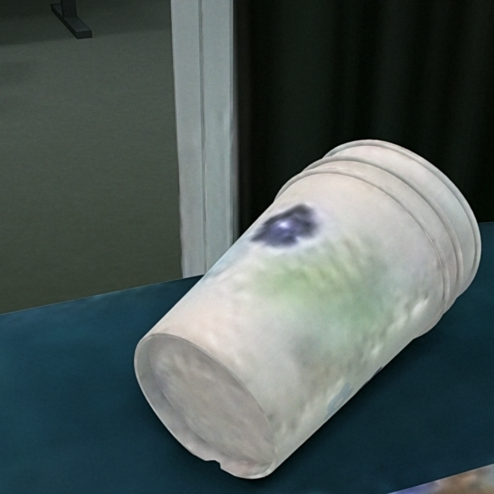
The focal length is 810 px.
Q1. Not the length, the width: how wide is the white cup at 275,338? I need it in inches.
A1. Probably around 2.2 inches.

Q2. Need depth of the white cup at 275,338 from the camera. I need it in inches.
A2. I'd say 8.4 inches.

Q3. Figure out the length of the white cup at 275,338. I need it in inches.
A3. Around 4.0 inches long.

